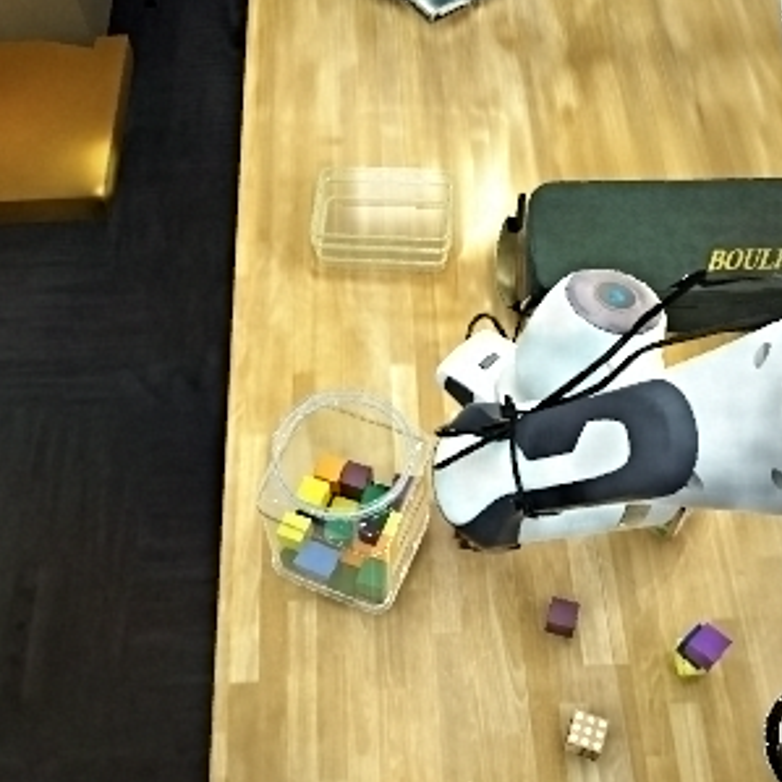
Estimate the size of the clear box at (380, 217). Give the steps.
Physical size ≈ 15.7 cm
Edge pixels: (311, 215), (452, 221)
Size in the image = sqrt((452 - 311)^2 + (221 - 215)^2) = 141 px
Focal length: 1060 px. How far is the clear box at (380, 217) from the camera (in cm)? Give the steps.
Distance = focal length * physical size / size in the image = 1060 * 15.7 / 141 = 118.0 cm
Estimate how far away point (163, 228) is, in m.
2.263
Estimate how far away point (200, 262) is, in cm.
220.7
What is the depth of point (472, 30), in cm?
142.8
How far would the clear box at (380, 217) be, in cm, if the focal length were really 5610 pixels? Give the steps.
Distance = focal length * physical size / size in the image = 5610 * 15.7 / 141 = 624.7 cm
